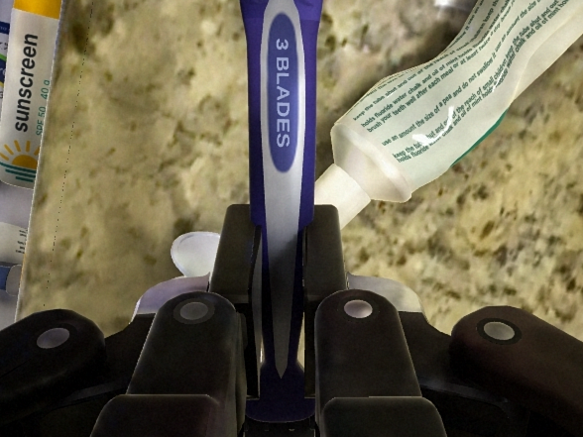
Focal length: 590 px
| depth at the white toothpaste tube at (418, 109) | 7.3 inches |
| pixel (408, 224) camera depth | 9.0 inches |
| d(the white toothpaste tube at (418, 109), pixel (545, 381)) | 5.1 inches |
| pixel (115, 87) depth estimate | 8.1 inches |
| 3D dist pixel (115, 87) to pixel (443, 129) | 4.4 inches |
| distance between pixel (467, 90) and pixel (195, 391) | 5.8 inches |
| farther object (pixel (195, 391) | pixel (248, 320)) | pixel (248, 320) |
